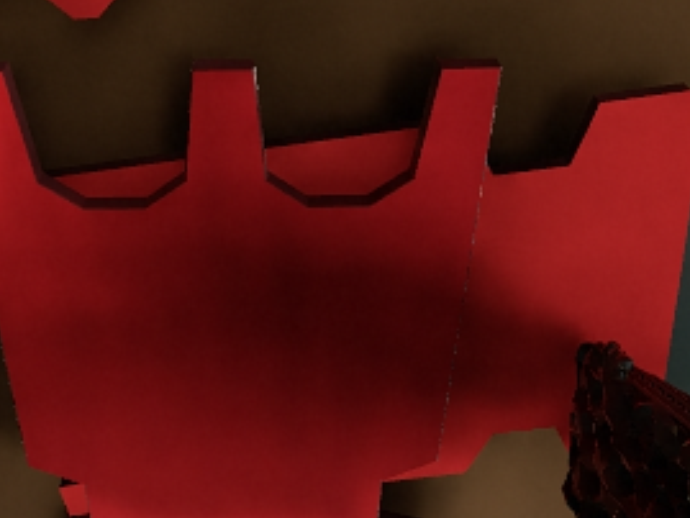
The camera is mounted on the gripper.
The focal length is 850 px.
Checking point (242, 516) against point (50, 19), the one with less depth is point (50, 19).
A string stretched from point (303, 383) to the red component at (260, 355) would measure 0.7 centimeters.
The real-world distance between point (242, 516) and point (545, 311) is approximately 4.6 centimeters.
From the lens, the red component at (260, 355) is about 9.5 centimeters away.
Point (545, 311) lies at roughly 9.8 centimeters from the camera.
